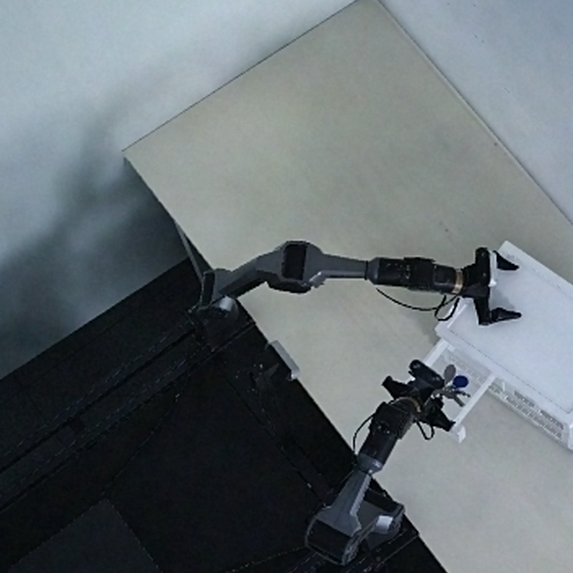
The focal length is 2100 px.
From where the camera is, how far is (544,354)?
4305mm

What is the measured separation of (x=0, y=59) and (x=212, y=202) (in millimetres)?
733

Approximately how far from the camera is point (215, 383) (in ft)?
15.153

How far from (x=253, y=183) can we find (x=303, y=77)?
0.937 feet

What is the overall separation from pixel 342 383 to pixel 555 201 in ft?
2.044

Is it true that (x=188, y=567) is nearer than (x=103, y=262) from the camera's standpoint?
Yes

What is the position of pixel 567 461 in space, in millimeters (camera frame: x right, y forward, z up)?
(596, 4458, -371)

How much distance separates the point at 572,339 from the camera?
4.310m

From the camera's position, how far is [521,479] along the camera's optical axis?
14.620 feet

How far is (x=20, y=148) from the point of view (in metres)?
4.562

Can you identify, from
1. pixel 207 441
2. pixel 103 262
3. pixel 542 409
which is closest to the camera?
pixel 542 409

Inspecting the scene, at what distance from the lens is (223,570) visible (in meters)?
4.465

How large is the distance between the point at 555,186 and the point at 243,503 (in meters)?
0.965

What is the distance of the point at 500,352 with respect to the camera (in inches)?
170.00

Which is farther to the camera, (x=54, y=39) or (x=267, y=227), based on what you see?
(x=267, y=227)

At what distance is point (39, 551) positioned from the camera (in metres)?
4.456

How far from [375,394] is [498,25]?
2.858 ft

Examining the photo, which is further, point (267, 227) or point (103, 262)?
point (103, 262)

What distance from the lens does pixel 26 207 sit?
15.744 ft

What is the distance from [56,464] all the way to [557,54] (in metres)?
1.433

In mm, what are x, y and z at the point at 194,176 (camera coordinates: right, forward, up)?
(-210, 4800, 251)

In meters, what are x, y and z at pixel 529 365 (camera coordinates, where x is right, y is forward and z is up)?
(0.498, 4.300, -0.162)

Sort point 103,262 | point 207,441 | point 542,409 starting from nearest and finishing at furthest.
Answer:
point 542,409
point 207,441
point 103,262
